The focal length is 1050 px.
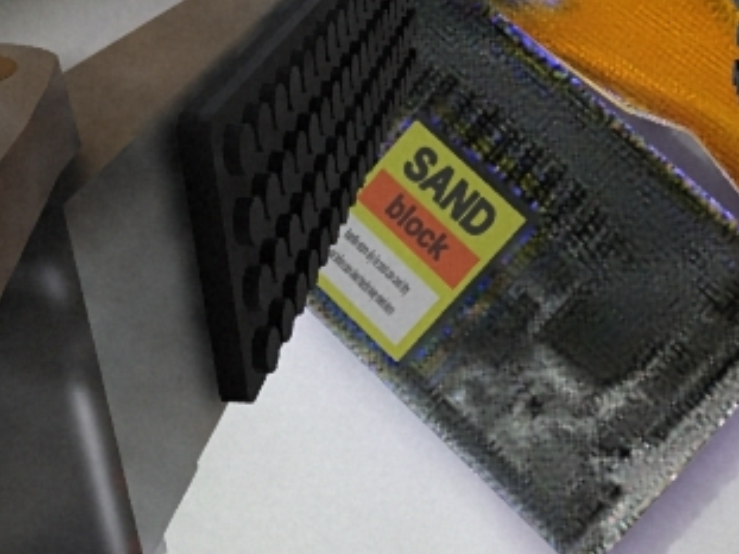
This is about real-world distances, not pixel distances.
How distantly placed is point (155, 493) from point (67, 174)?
19 millimetres

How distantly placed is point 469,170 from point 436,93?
0.022m

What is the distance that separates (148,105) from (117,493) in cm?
2.1

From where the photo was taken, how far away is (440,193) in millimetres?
262

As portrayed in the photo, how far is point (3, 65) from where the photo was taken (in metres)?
0.053

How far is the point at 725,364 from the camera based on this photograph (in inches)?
9.31

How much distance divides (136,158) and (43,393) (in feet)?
0.043

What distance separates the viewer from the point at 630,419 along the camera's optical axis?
0.242 m

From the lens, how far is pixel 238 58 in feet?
0.240

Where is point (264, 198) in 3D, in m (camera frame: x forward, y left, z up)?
(0.070, 0.006, 0.005)

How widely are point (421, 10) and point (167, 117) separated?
0.715 ft

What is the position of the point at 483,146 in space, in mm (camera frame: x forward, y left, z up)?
(261, -29, 33)

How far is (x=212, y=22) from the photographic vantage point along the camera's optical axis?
0.078 metres

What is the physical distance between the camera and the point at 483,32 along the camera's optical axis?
0.868ft

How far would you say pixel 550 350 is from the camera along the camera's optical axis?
0.822ft

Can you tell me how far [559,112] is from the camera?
256mm

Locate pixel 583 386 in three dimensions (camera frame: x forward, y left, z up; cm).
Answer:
(24.7, -5.2, -2.6)
